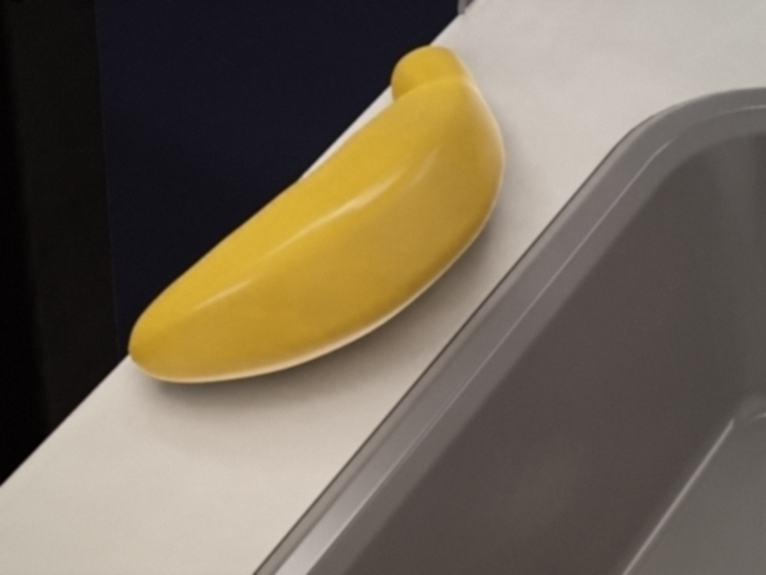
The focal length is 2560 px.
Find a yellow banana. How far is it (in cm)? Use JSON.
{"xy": [427, 194], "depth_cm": 50.1}
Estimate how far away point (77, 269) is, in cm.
77.0
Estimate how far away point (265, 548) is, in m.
0.47
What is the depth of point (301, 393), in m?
0.50
